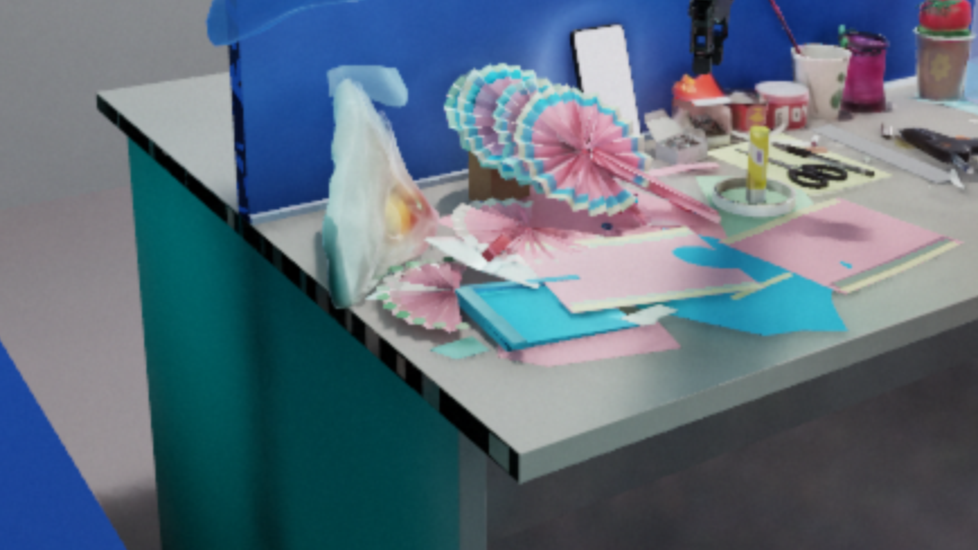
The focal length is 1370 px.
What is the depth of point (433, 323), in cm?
113.6
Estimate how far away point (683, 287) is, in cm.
122.9
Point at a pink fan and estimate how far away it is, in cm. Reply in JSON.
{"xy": [440, 282], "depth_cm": 120.7}
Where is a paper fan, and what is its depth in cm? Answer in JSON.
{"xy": [578, 158], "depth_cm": 135.9}
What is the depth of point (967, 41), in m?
1.774
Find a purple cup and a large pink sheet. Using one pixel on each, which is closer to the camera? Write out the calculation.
Purple cup: at (861, 86), depth ≈ 173.7 cm
Large pink sheet: at (659, 271), depth ≈ 126.4 cm
Compare the depths: 126.4 < 173.7
Closer: large pink sheet
